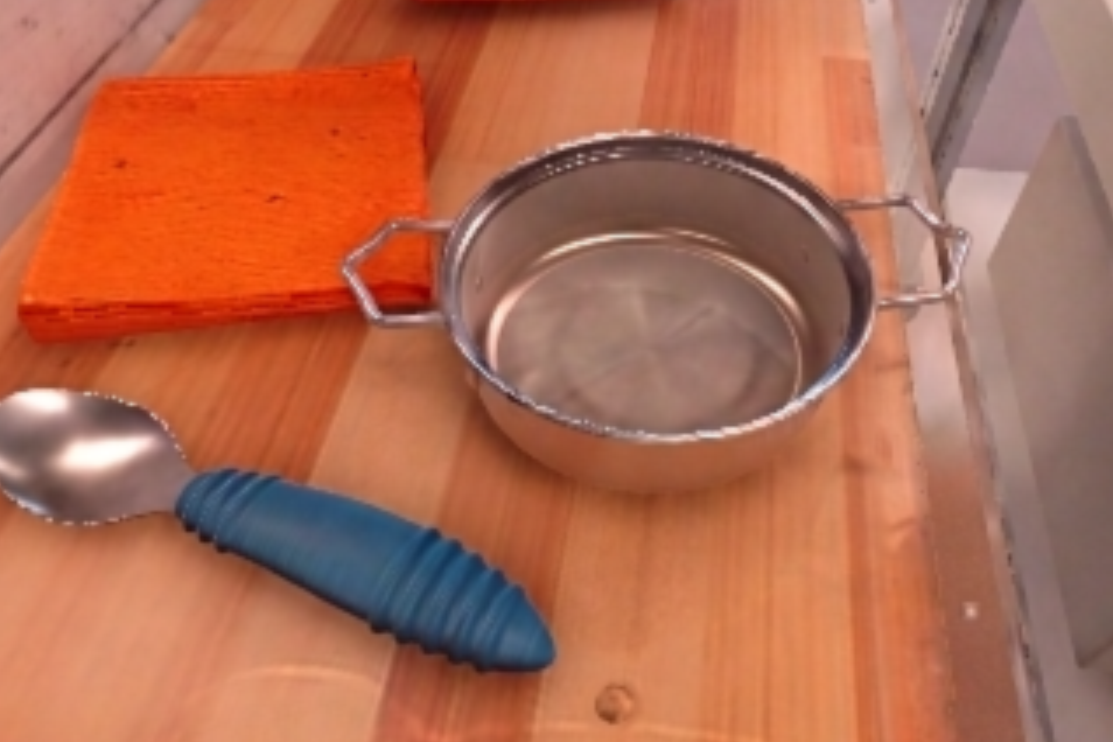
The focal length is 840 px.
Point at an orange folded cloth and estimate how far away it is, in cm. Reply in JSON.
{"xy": [299, 152], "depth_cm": 24.1}
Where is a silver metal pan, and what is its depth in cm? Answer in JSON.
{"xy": [561, 327], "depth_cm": 21.4}
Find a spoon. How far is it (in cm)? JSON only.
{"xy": [337, 547], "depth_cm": 15.8}
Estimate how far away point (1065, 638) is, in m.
0.51
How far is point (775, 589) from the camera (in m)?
0.17
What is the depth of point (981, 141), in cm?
112.9
